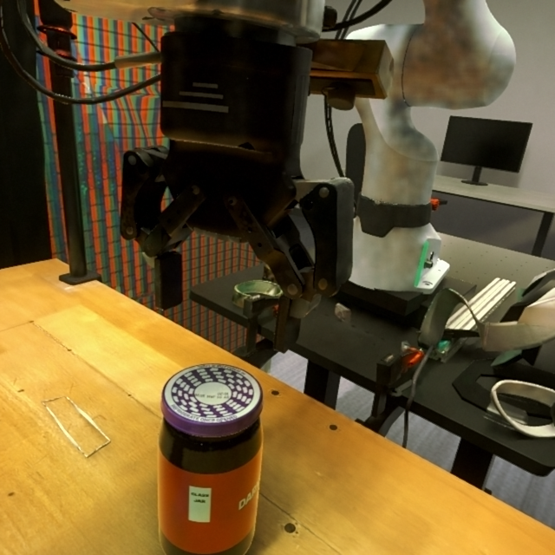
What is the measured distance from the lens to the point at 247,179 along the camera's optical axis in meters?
0.235

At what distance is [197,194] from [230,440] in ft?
0.491

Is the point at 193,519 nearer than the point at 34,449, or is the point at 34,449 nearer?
the point at 193,519

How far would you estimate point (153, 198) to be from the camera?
28.6 centimetres

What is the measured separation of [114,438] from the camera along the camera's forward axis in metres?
0.423

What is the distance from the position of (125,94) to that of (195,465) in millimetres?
284

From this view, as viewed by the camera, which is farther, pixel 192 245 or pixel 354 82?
pixel 192 245

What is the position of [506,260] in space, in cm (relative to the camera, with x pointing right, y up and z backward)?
(60.4, 4.5, -116.7)

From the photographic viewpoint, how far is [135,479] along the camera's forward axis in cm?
38.0

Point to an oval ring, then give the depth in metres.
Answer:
(525, 388), 0.514 metres

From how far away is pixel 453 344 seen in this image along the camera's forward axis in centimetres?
65.9

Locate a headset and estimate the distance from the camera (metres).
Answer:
(532,334), 0.518 metres

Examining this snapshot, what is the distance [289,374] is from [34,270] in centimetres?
146.2

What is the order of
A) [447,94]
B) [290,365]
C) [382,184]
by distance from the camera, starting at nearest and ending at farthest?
[447,94]
[382,184]
[290,365]

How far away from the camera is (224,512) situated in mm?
286

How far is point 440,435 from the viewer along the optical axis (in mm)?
1770

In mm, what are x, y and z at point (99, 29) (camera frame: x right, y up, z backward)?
(-418, 581, -1040)

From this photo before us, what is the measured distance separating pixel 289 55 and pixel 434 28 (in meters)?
0.474

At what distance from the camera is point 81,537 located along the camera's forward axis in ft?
1.074
